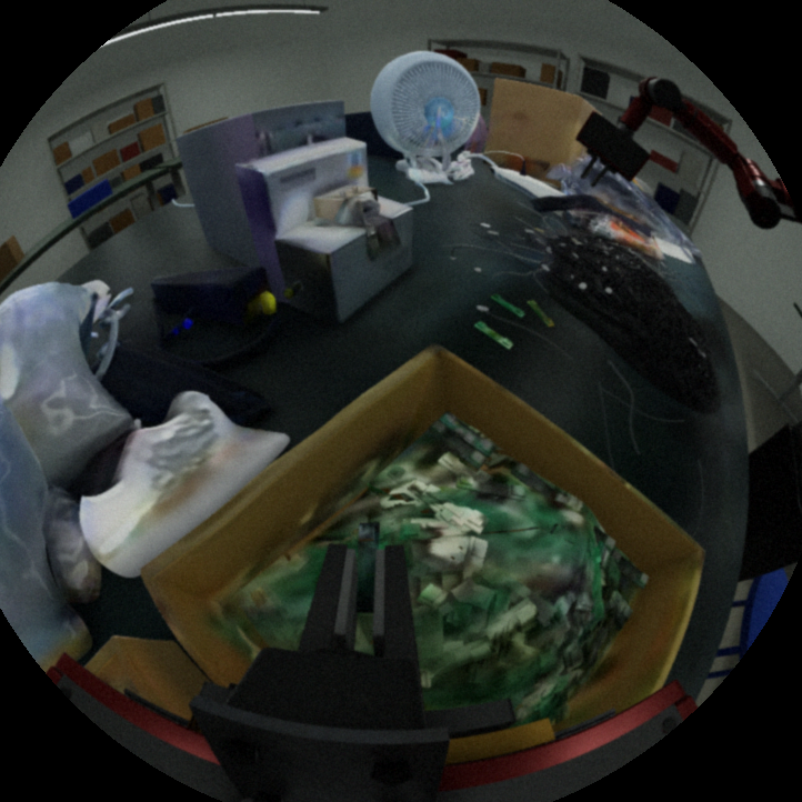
Measured only along the gripper's pointing direction, how far away from the fingertips is the light grey box at [301, 176]? (in millimeters) Answer: 167 mm
can u tell if the light grey box at [301, 176] is left or right of gripper Answer: left
Vertically, in the gripper's view, how far is the light grey box at [301, 176] from the jaws' center line? (in millimeters) Answer: up by 214 mm
